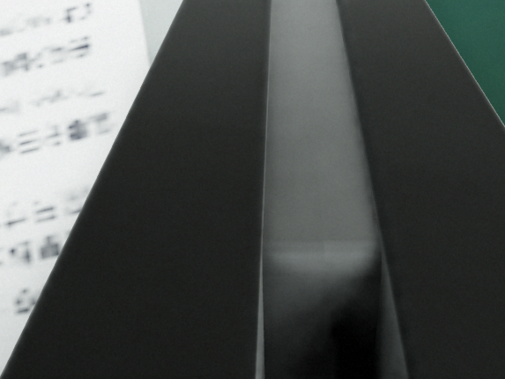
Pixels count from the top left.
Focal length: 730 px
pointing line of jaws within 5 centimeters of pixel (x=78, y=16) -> Yes
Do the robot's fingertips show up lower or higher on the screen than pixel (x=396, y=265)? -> The robot's fingertips are higher in the picture.
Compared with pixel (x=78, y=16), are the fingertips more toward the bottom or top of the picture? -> The fingertips are closer to the bottom edge than pixel (x=78, y=16).
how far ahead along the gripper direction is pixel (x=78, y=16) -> About 1.1 centimeters, forward only.
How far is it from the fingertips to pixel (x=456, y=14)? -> 5.8 centimeters away.
